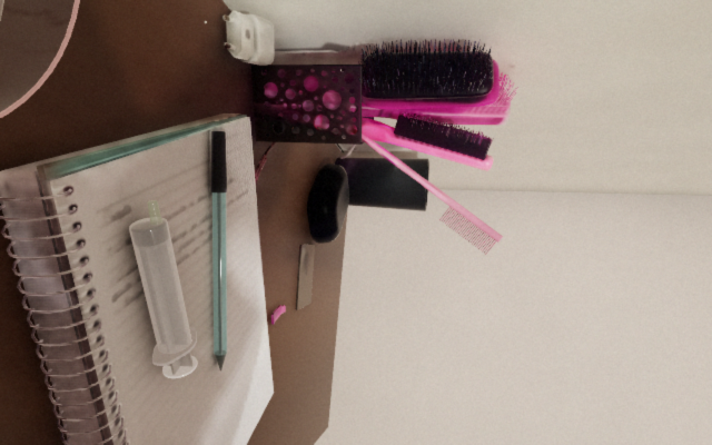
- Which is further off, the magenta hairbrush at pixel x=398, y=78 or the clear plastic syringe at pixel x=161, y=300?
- the magenta hairbrush
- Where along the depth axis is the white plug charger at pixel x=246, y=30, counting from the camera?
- 37.5 cm
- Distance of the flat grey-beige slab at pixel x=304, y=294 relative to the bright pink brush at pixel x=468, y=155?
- 30.6 cm
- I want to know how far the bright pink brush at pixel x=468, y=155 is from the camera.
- 43.1 cm
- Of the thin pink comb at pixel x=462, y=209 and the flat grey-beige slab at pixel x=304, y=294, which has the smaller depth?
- the thin pink comb
